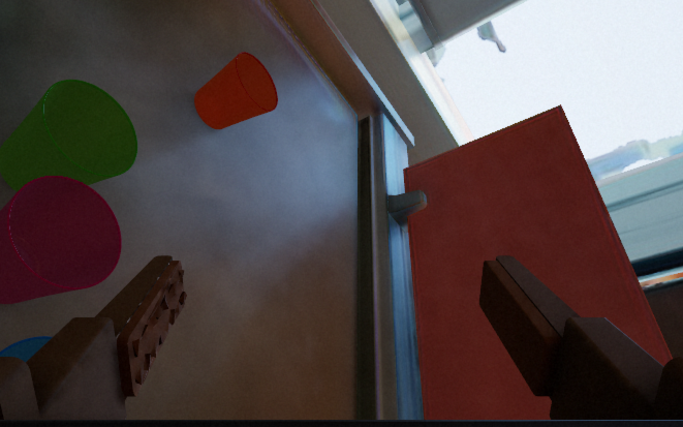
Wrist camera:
What is the distance between the camera and the magenta plastic cup located at <59, 257>? Use a full sentence. The distance from the camera to the magenta plastic cup located at <59, 257> is 37.5cm.
What is the distance between the camera and the red-orange plastic cup located at <250, 86>? Use a full sentence. The distance from the camera to the red-orange plastic cup located at <250, 86> is 65.3cm.
What is the distance between the camera and the green plastic cup located at <78, 125>? Use a full sentence. The distance from the camera to the green plastic cup located at <78, 125> is 40.9cm.
What is the distance between the camera and the spot at <106, 414>? Use a full sentence. The distance from the camera to the spot at <106, 414> is 8.2cm.
What is the distance between the camera and the spot at <140, 325>? Use a full sentence. The distance from the camera to the spot at <140, 325> is 9.2cm.
What is the distance between the camera and the spot at <550, 388>? Use a full sentence. The distance from the camera to the spot at <550, 388> is 9.2cm.
